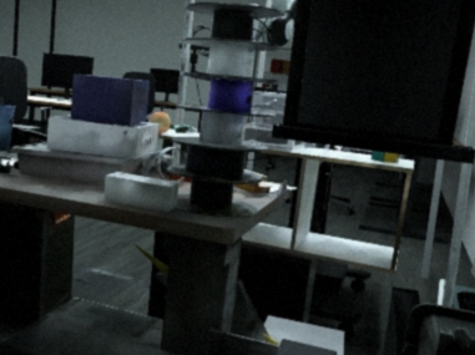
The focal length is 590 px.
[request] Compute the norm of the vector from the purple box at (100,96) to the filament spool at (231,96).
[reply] 0.36 m
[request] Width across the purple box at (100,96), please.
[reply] 0.11 m
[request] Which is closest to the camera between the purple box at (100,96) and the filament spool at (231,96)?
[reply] The filament spool
